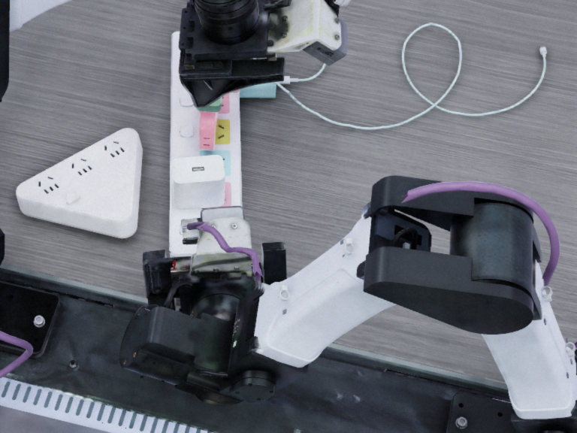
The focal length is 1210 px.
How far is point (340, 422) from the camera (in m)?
1.229
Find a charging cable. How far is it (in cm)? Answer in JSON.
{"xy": [542, 49], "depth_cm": 147.9}
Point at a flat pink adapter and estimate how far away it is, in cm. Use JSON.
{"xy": [205, 128], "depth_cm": 130.3}
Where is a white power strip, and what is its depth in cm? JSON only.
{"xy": [88, 204], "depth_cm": 128.8}
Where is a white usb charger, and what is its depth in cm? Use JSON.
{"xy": [203, 178], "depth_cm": 126.5}
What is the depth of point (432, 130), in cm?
141.9
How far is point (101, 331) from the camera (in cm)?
126.3
